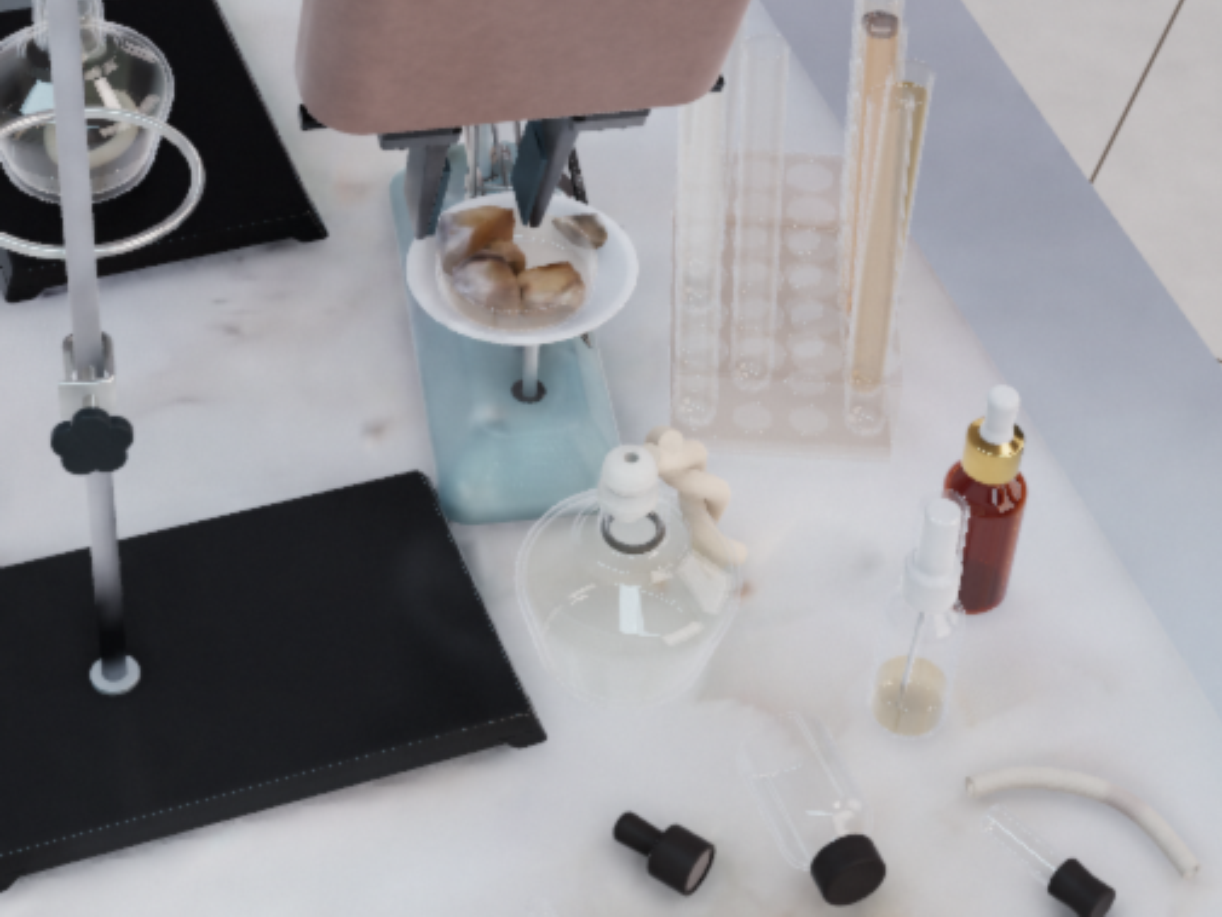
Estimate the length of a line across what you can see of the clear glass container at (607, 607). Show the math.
Real span ≈ 8.0 cm
Opposite edges: (541, 660), (720, 518)
Span in the image = √((720 - 541)² + (660 - 518)²) = 228 px
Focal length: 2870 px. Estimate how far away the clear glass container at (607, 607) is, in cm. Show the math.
Distance = focal length × real span / span in the image = 2870 × 8.0 / 228 = 100.7 cm
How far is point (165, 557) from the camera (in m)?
1.016
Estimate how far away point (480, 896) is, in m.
0.933
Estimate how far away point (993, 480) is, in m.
1.007
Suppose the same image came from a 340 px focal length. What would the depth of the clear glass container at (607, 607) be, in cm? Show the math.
Distance = focal length × real span / span in the image = 340 × 8.0 / 228 = 11.9 cm
